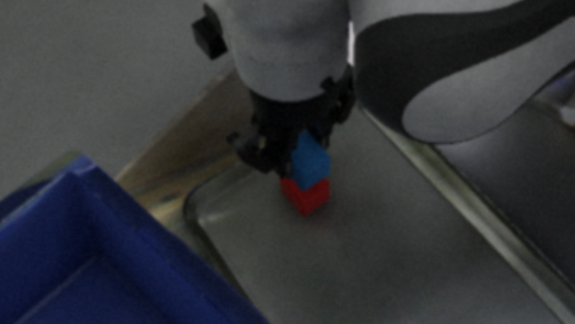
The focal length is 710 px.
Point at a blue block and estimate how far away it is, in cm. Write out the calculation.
Position in the image: (307, 165)
Opposite edges: (293, 171), (322, 147)
Apparent span = √((322 − 293)² + (171 − 147)²) = 38 px
Physical span ≈ 3.6 cm
Depth = focal length × physical span / apparent span = 710 × 3.6 / 38 = 67.3 cm
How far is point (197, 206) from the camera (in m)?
0.762
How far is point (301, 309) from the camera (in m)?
0.687
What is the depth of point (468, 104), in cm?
37.9
